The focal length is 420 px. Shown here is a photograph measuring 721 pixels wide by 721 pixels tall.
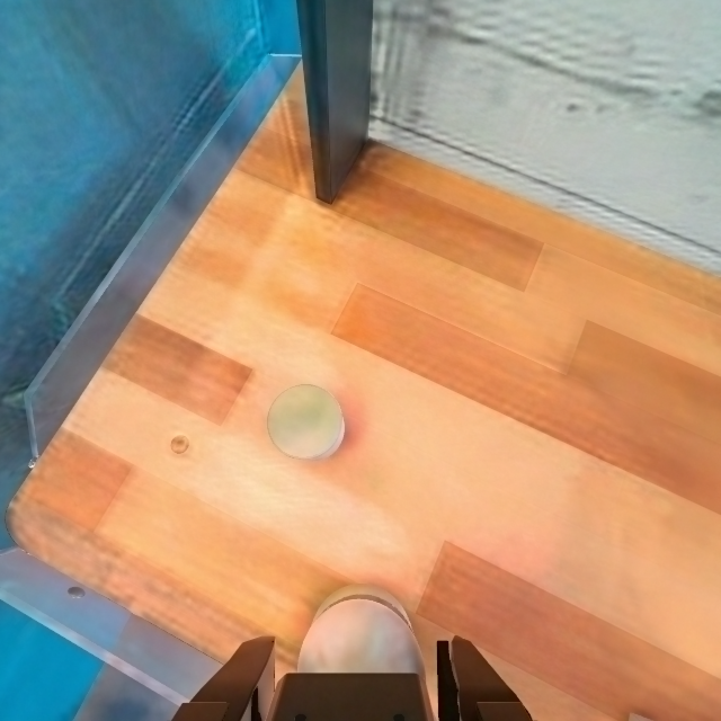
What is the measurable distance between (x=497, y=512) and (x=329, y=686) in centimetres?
12.0

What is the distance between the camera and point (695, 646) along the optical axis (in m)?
0.167

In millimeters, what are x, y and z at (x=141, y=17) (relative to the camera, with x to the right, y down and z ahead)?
(-112, -176, 217)

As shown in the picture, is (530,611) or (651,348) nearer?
(530,611)

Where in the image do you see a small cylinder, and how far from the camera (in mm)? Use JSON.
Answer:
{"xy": [309, 418], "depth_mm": 159}

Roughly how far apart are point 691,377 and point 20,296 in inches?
12.98

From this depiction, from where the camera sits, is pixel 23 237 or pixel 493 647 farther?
pixel 23 237

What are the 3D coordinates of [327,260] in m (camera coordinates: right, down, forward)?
(-0.016, -0.049, 0.209)

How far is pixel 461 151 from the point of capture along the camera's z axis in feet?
0.684

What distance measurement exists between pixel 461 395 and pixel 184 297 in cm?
13.9

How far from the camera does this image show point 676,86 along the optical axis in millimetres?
143

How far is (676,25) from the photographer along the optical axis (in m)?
0.129

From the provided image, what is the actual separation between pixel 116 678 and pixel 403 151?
2.640ft

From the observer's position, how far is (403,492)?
0.595 ft

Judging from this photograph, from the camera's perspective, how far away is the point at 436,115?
0.196 metres

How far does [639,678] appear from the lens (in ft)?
0.539

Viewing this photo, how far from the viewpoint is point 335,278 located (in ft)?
0.678
